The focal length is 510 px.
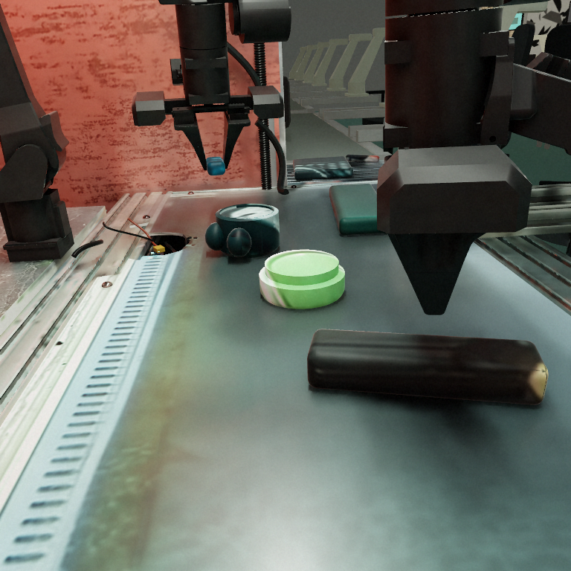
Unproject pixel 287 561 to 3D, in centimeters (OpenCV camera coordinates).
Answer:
(0.1, 12.7, 23.6)

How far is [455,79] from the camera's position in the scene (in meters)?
0.248

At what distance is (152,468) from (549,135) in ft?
0.909

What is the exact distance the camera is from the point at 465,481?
0.276 meters

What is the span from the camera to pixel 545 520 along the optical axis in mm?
251

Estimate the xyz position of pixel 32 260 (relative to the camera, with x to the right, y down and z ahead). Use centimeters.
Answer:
(-31.0, -3.1, 62.9)

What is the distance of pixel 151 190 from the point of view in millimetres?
952

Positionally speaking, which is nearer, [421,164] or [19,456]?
[421,164]

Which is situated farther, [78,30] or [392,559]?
[78,30]

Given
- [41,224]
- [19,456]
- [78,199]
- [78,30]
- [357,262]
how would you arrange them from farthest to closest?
[78,199] → [78,30] → [41,224] → [357,262] → [19,456]

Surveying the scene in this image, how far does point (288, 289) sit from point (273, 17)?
0.339 m

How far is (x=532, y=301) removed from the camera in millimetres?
471

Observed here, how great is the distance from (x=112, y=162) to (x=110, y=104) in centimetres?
9.9

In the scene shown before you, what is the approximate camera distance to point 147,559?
0.786 feet

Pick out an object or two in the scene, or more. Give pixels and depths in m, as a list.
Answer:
- round tin [298,280]: 0.467 m
- dark flat rectangular block [318,166]: 1.029 m
- long dark block [407,367]: 0.334 m
- dark teal cylinder [239,240]: 0.571 m

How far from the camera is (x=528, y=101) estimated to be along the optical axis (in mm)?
248

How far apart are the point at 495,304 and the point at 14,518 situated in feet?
1.321

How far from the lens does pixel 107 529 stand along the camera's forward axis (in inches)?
10.07
